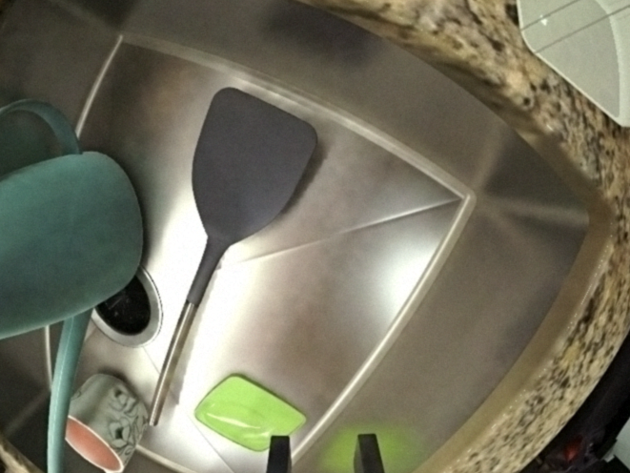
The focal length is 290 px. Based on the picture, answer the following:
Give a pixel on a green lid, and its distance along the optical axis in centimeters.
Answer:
(266,416), 27.6 centimeters

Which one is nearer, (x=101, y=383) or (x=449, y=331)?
(x=449, y=331)

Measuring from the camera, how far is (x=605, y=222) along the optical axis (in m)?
0.090

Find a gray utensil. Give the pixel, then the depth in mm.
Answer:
[230, 164], 210 mm

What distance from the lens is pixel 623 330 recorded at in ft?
0.321

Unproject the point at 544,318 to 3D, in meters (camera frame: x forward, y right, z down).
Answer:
(0.112, 0.121, 0.041)

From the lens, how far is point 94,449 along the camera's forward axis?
0.214 meters

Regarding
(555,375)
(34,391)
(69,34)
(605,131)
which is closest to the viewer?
(605,131)

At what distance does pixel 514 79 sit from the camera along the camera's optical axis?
7.4 cm

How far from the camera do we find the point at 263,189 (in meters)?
0.214

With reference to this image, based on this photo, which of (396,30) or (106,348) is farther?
(106,348)

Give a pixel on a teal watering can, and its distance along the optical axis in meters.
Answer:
(38, 272), 0.116 meters

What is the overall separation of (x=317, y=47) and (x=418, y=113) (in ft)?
0.213

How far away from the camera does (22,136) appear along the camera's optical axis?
5.69 inches

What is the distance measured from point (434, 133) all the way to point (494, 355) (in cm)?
13.7

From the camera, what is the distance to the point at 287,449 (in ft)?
0.270

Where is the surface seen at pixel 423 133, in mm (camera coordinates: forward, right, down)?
(170, 71, -67)

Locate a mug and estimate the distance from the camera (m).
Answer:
[122, 414], 0.227 m

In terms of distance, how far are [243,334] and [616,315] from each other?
0.299 m

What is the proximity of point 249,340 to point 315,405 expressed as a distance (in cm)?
10.6

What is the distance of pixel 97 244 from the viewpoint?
169mm
